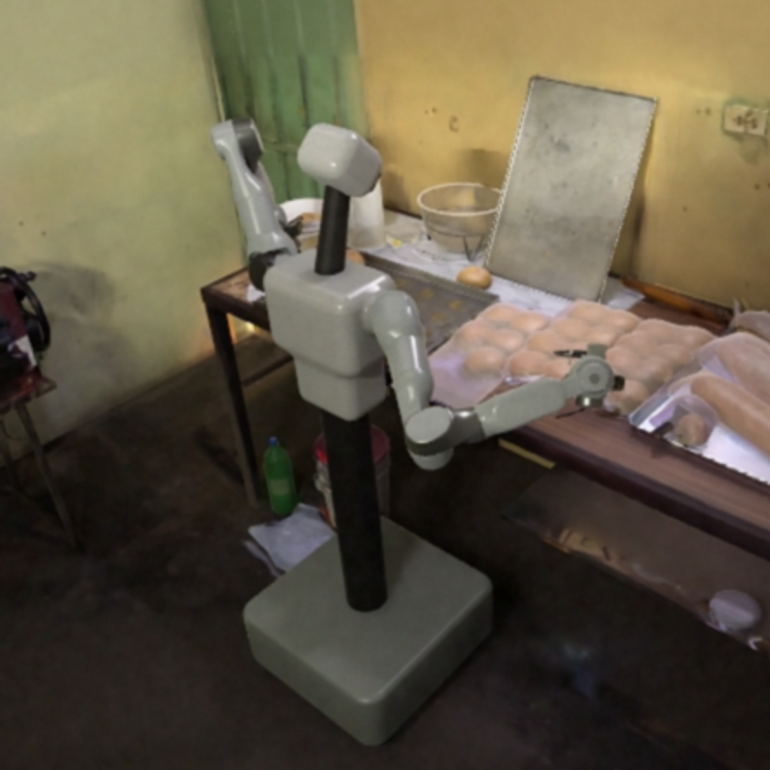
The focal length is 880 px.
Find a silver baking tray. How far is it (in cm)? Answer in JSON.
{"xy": [552, 251], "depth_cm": 280.6}
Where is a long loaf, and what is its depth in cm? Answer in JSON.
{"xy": [765, 445], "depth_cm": 206.1}
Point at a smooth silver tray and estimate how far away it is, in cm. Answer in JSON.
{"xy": [731, 455], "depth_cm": 210.3}
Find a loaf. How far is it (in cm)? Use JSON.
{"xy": [769, 327], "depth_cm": 243.6}
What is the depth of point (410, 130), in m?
3.264
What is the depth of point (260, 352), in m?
4.463
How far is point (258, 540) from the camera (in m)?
3.228
